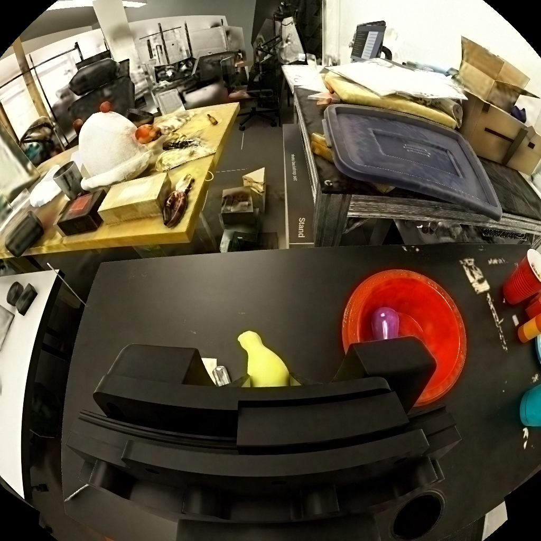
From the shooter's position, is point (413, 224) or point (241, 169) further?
point (241, 169)

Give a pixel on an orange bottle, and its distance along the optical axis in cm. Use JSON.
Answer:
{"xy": [525, 330], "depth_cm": 23.0}

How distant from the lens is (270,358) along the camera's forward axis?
0.144 m

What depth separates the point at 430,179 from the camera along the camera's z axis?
31.0 cm

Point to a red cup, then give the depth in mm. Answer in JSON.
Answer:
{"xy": [522, 277], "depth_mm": 241}

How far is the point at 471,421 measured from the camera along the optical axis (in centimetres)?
19.8

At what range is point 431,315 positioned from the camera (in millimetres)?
277

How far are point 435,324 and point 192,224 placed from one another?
0.435 metres

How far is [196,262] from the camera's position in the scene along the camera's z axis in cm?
37.9

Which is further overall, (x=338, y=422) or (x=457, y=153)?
(x=457, y=153)

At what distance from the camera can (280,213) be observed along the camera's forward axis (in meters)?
1.485

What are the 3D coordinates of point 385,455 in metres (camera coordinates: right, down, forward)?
(0.017, 0.027, 0.024)

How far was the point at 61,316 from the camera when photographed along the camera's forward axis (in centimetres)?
114.5

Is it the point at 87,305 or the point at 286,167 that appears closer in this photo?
the point at 87,305

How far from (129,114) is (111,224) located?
68.3 centimetres

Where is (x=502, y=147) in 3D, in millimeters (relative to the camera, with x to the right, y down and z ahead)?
(699, -370, 395)

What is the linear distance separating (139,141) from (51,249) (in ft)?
1.181

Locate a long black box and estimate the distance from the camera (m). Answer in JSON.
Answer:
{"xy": [298, 206], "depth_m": 0.531}

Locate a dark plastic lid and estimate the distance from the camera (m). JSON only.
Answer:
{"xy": [372, 140], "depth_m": 0.353}

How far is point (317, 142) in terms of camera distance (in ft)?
1.255

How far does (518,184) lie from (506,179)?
5.8cm
